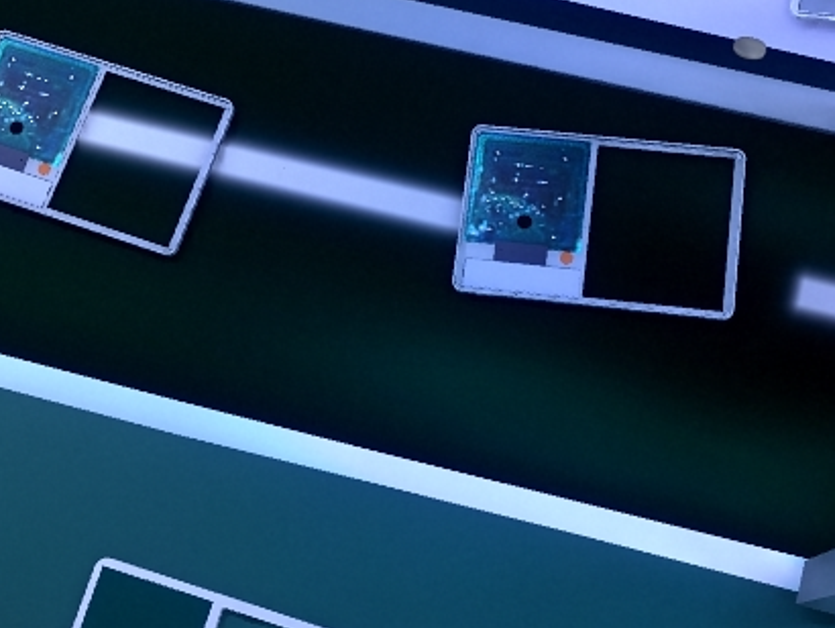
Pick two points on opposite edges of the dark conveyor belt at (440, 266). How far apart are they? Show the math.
Physical span ≈ 40.7 cm
Edge pixels: (399, 456), (486, 59)
Span in the image = √((486 − 399)² + (456 − 59)²) = 406 px
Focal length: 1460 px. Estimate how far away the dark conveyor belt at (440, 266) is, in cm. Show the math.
Depth = focal length × physical span / span in the image = 1460 × 40.7 / 406 = 146.4 cm
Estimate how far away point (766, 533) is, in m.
1.334
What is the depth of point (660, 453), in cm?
136.0
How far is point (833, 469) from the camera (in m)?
1.345
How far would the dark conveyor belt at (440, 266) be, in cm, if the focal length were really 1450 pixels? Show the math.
Depth = focal length × physical span / span in the image = 1450 × 40.7 / 406 = 145.4 cm
